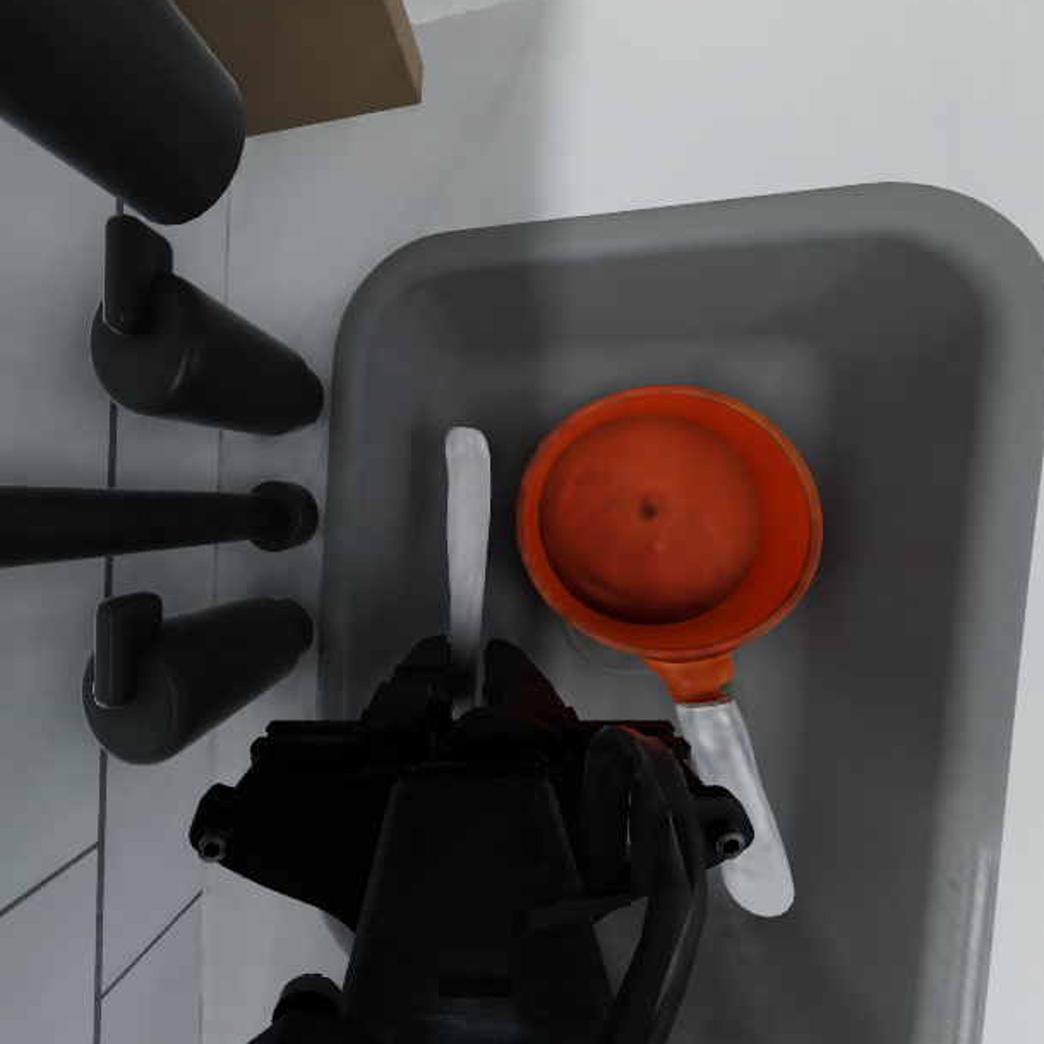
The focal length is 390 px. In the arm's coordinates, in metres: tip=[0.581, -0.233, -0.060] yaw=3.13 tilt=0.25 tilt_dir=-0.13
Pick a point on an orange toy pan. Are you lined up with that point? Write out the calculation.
Orange toy pan: at (611, 528)
Going straight down, the gripper lands at: (485, 635)
Offset right in the image: about 0.049 m
Offset up in the image: about 0.048 m
Image right, in the arm's axes = (cos(yaw), sin(yaw)) = (cos(3.13), sin(3.13)) = (-1.000, 0.012)
Image up, in the arm's axes = (-sin(yaw), cos(yaw)) = (-0.012, -1.000)
Move = offset right * image right + offset up * image up = 0.049 * (-1.000, 0.012) + 0.048 * (-0.012, -1.000) = (-0.050, -0.047) m
Target = tip + move = (0.581, -0.233) + (-0.050, -0.047) = (0.531, -0.280) m
Length of the move = sqrt((-0.050)^2 + (-0.047)^2) = 0.069 m
Lined up (within 0.02 m)? 0.069 >= 0.02, so no
